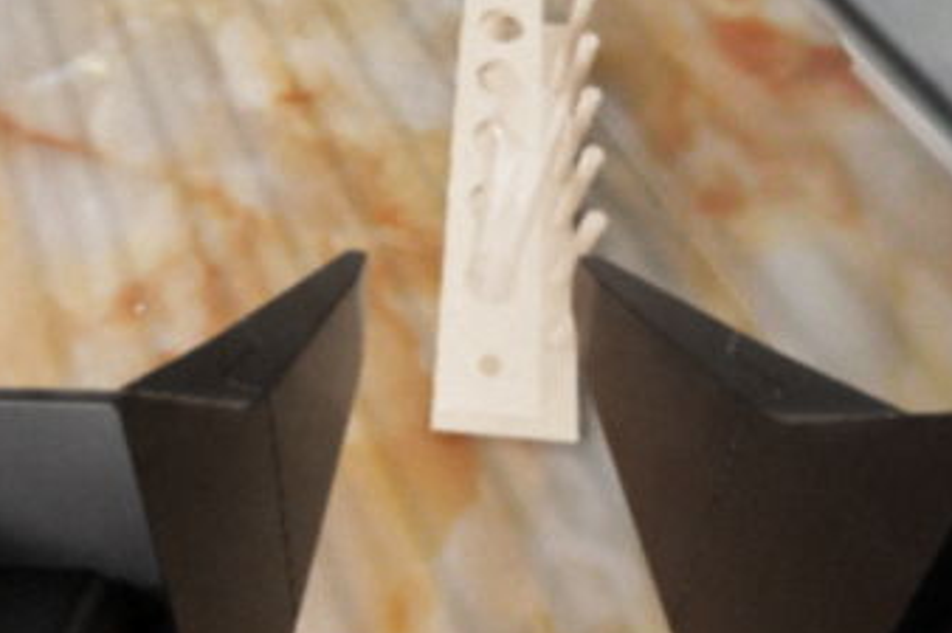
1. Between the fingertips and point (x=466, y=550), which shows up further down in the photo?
point (x=466, y=550)
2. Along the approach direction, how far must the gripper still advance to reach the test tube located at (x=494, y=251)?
~5.6 centimetres
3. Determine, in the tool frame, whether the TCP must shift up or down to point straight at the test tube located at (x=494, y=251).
down
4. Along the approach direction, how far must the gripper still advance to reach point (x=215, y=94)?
~24.7 centimetres
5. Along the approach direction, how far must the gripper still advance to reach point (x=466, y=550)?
~7.4 centimetres
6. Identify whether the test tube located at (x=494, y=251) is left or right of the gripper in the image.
right
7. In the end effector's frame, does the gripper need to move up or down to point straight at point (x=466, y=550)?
down
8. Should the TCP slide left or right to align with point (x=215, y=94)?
left
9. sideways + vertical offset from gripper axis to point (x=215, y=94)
13.4 centimetres to the left / 2.1 centimetres down
